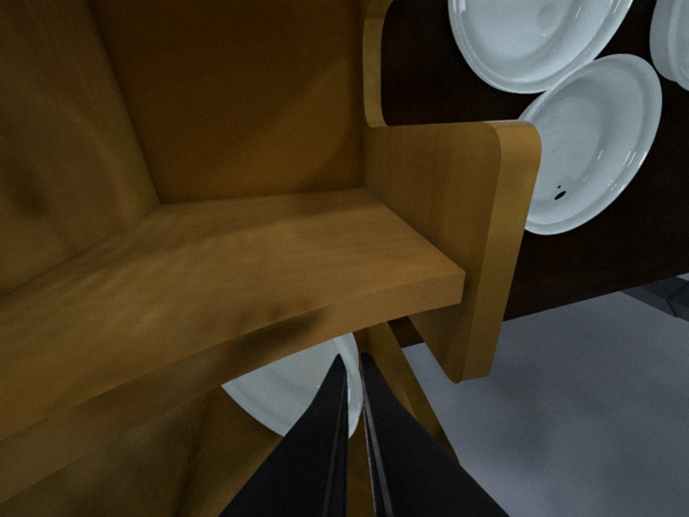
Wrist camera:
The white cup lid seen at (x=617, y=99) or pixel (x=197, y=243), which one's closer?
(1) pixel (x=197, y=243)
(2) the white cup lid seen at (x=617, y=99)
1
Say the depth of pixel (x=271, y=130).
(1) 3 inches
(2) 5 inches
2
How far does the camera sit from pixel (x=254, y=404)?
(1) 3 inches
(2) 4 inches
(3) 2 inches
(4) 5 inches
4
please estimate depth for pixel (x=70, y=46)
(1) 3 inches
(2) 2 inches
1
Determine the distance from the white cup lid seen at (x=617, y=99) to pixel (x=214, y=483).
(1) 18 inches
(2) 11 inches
2
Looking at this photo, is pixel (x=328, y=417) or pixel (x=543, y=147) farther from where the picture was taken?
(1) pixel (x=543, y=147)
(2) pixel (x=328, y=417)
1
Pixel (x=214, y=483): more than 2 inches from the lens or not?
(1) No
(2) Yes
2
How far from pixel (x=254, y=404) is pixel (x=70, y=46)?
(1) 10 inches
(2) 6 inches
2
